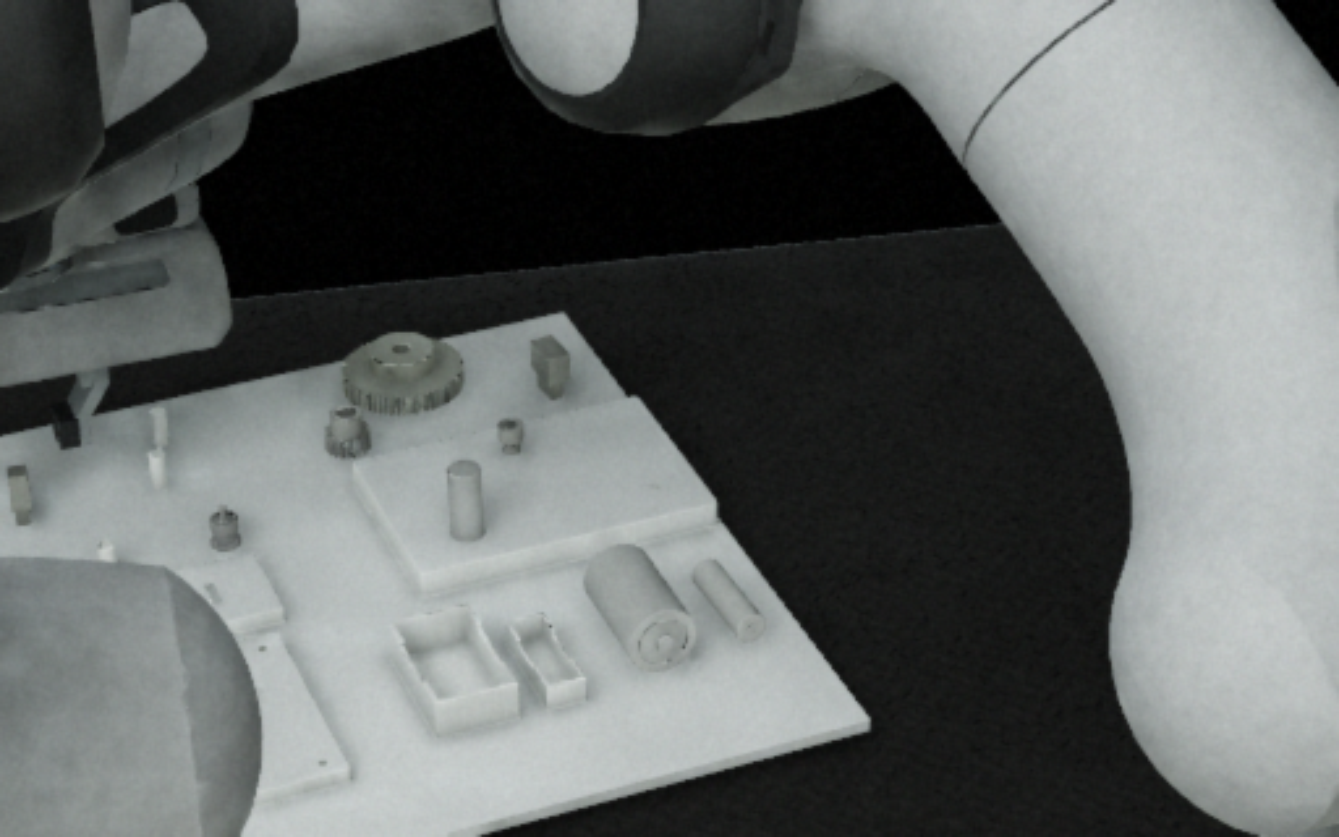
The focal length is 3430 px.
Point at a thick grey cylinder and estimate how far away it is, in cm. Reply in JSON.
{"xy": [644, 621], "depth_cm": 153.2}
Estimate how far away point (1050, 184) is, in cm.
106.4
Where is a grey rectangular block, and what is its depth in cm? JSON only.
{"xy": [550, 362], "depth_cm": 173.0}
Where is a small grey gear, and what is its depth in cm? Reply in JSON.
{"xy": [354, 435], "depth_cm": 169.9}
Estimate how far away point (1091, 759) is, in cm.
150.5
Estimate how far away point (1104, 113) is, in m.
1.050
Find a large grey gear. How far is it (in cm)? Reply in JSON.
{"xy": [404, 370], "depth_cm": 173.8}
